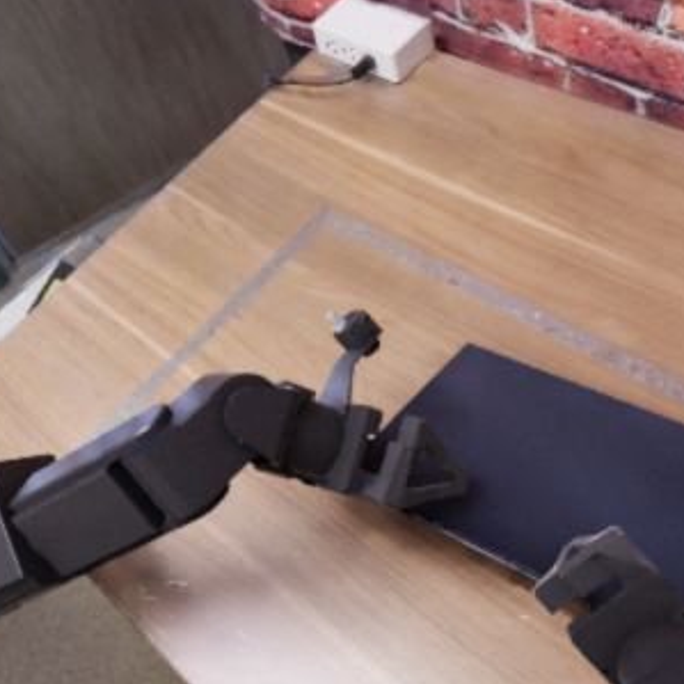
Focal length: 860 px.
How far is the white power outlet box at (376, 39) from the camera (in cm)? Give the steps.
True span ≈ 14.8 cm
Endpoints: (318, 20), (427, 56)
Span in the image = √((427 - 318)² + (56 - 20)²) = 115 px
Distance = focal length × true span / span in the image = 860 × 14.8 / 115 = 110.7 cm
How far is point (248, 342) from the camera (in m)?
0.92
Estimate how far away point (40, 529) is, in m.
0.64
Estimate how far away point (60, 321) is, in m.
1.02
